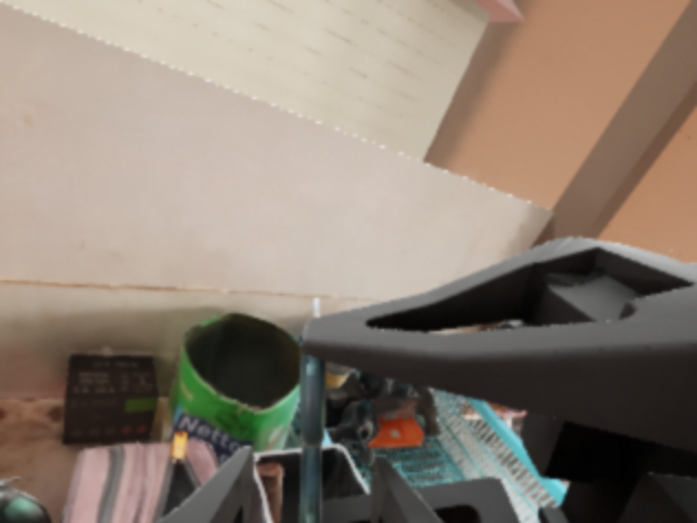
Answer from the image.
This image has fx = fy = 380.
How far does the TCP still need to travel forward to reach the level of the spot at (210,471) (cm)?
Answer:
The spot at (210,471) is 15.2 cm ahead.
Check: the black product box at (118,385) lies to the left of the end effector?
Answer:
Yes.
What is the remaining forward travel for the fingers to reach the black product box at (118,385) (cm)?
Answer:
The black product box at (118,385) is 28.5 cm ahead.
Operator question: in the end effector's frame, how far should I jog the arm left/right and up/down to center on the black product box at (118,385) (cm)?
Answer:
To center the black product box at (118,385) on the tool axis, the gripper moves 23.2 cm to the left and 16.1 cm down.
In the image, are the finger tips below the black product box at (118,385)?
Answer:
Yes.
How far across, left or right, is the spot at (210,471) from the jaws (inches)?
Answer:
Best guess: 3.4 in to the left.
